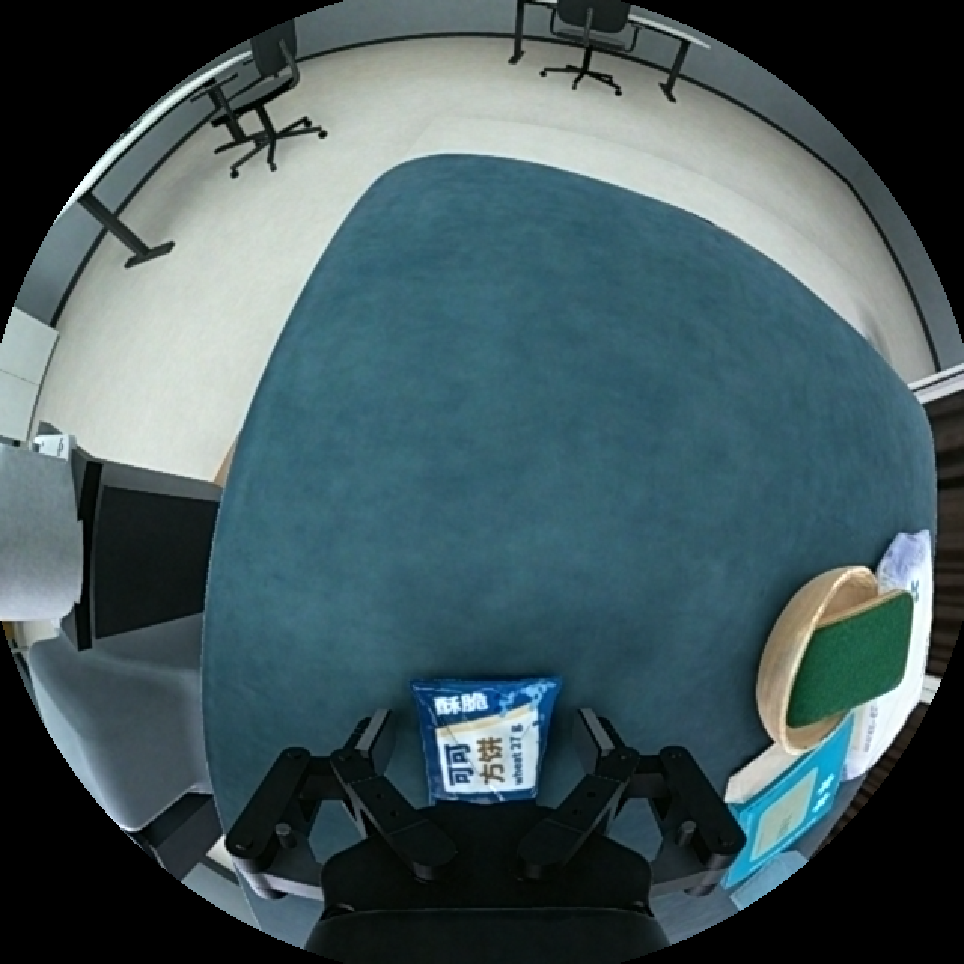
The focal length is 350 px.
Q: Moving forward 3 centimeters along where it's aimed, does the hand stay short of point (106,580)?
A: No
Q: fingertips—point (127,588) distance?
A: 32.7 centimeters
Q: how far forward must the claw go to be level with point (195,550)
A: 13.6 centimeters
Q: How far do I shift left or right to line up with point (195,550)?
A: 31.5 centimeters left
Q: what's the in-plane offset to point (106,580) from the tool tip's line
A: 32.1 centimeters left, 3.5 centimeters up
Q: How far vertically does point (195,550) sit from the gripper's forward line, in the gripper's own frame?
A: 5.8 centimeters up
